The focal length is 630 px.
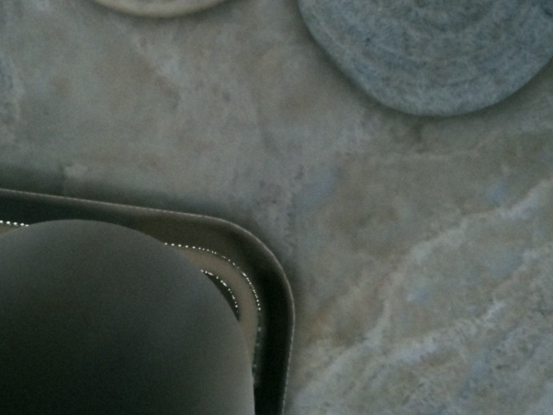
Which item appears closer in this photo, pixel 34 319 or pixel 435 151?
pixel 34 319

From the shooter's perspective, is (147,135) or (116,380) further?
(147,135)

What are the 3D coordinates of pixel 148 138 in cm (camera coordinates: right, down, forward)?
(-4.7, -2.6, 23.1)

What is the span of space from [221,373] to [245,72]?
14.8 cm

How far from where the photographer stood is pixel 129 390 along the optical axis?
0.237 ft

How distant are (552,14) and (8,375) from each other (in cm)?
22.2

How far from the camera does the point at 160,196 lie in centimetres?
23.2

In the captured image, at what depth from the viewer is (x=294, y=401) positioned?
234 millimetres

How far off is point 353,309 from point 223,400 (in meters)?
0.14

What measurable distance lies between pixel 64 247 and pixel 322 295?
0.14m

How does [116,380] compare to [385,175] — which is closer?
[116,380]

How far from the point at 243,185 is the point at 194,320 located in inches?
4.90

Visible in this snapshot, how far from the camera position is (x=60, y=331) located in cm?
7.6

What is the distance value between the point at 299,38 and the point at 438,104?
0.06 meters

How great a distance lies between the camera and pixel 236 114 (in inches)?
9.12

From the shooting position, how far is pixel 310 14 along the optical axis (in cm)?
22.4

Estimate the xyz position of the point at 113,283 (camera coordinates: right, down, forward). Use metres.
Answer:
(-0.026, 0.012, 0.102)

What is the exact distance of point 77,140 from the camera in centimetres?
23.1

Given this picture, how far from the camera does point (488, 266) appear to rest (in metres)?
0.23

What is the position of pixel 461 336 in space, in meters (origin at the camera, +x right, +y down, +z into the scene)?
(0.068, 0.048, 0.235)

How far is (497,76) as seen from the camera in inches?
8.85
